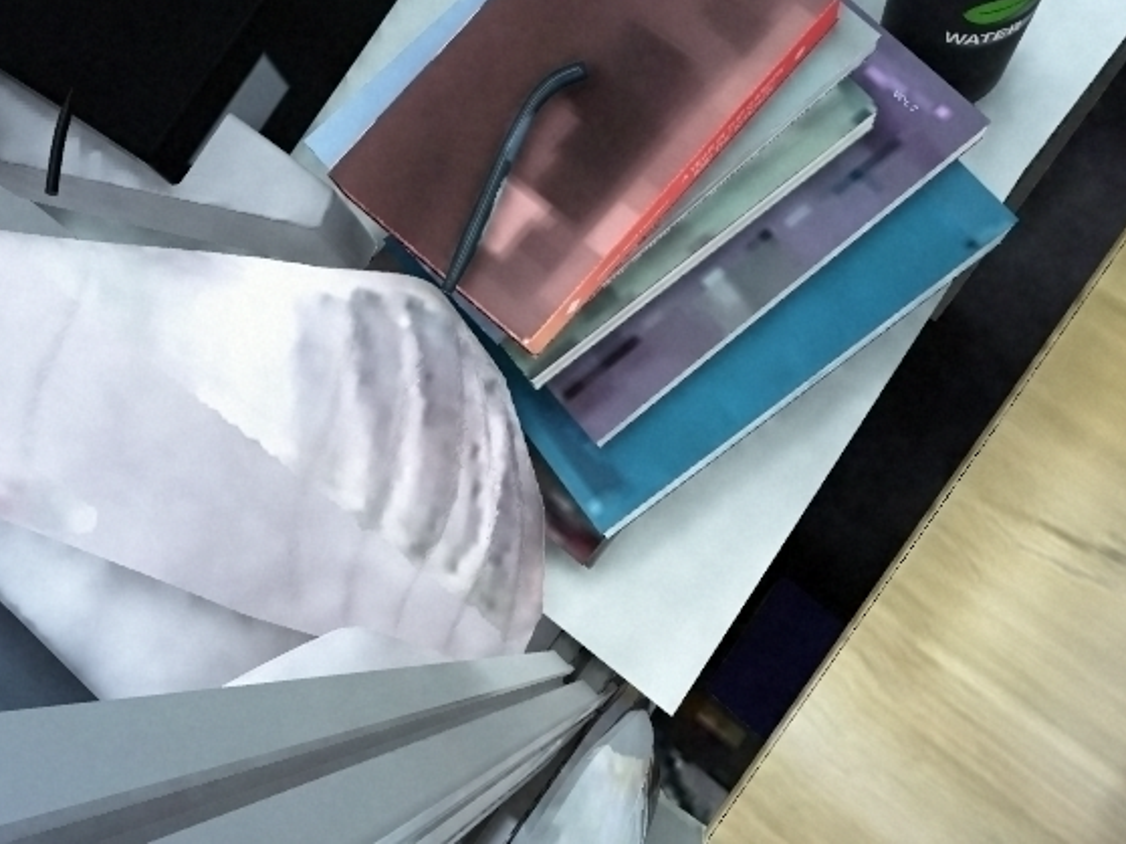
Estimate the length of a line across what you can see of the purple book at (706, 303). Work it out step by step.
Real size ≈ 27.2 cm
Endpoints: (589, 439), (918, 58)
Size in pixels = √((918 - 589)² + (439 - 58)²) = 503 px
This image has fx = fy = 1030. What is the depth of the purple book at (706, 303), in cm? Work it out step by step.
Depth = focal length × real size / size in pixels = 1030 × 27.2 / 503 = 55.7 cm
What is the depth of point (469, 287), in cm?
49.3
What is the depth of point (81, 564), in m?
0.637
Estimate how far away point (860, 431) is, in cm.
128.5
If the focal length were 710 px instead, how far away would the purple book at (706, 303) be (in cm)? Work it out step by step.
Depth = focal length × real size / size in pixels = 710 × 27.2 / 503 = 38.4 cm
